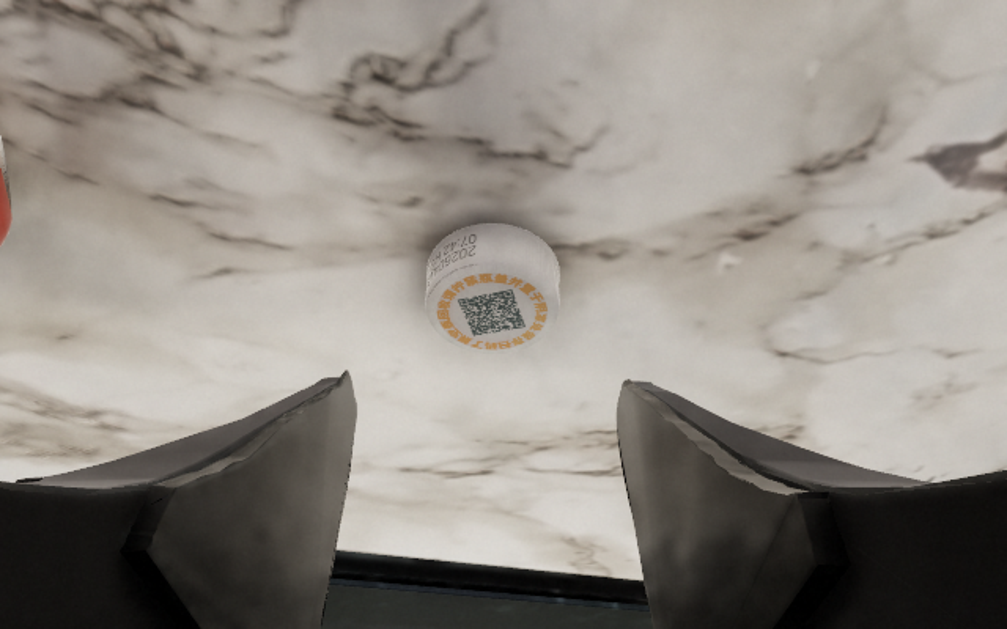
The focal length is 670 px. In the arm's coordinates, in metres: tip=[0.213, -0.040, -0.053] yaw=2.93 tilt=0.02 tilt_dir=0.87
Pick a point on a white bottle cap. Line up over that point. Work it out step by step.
White bottle cap: at (485, 290)
Going straight down, the gripper lands at: (492, 298)
Error right in the image ≈ -0.002 m
Error up in the image ≈ 0.003 m
Image right, in the arm's axes = (cos(yaw), sin(yaw)) = (cos(2.93), sin(2.93)) = (-0.978, 0.210)
Image up, in the arm's axes = (-sin(yaw), cos(yaw)) = (-0.210, -0.978)
Move = error right × image right + error up × image up = -0.002 × (-0.978, 0.210) + 0.003 × (-0.210, -0.978) = (0.001, -0.003) m
New position = tip + move = (0.213, -0.040) + (0.001, -0.003) = (0.214, -0.043) m
Distance to move = √(0.001² + (-0.003)²) = 0.003 m
Lined up to begin with (within 0.02 m)? 0.003 < 0.02, so yes
